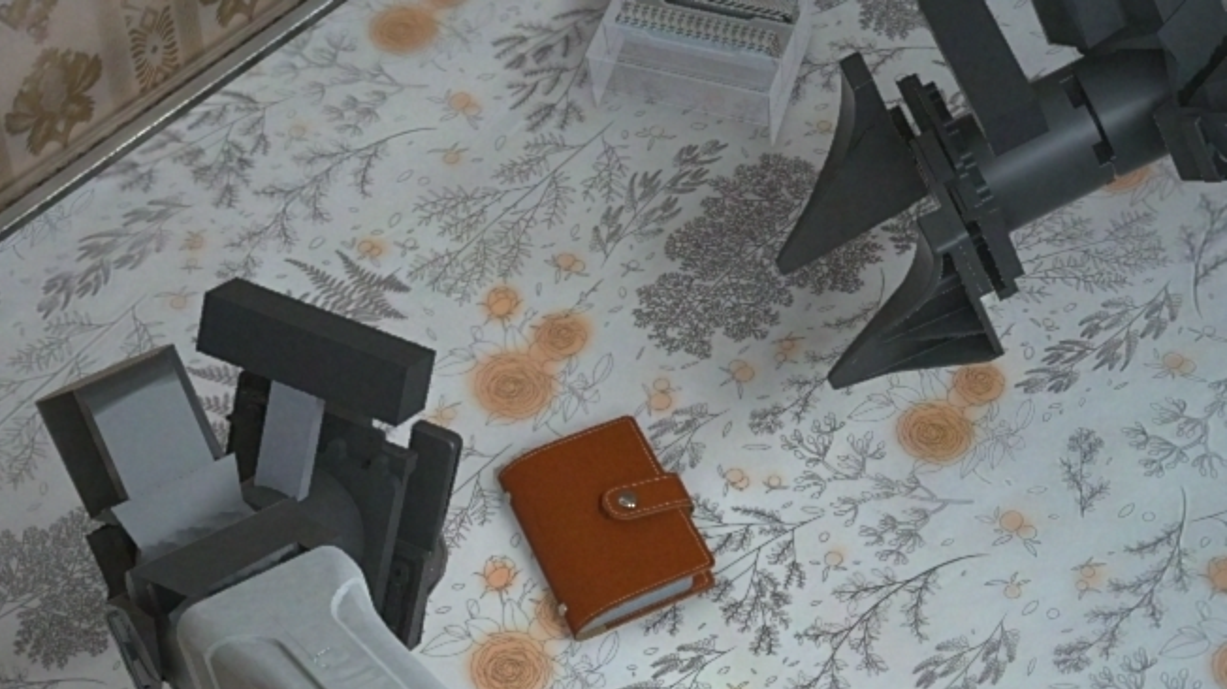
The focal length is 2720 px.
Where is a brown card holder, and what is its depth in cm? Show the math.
Location: (627, 511)
Endpoints: (536, 560), (684, 488)
Apparent size = sqrt((684 - 536)^2 + (560 - 488)^2) = 165 px
Actual size: about 8.2 cm
Depth = focal length * actual size / apparent size = 2720 * 8.2 / 165 = 135.2 cm
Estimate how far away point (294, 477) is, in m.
1.065
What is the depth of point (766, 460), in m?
1.392
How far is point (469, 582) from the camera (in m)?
1.352
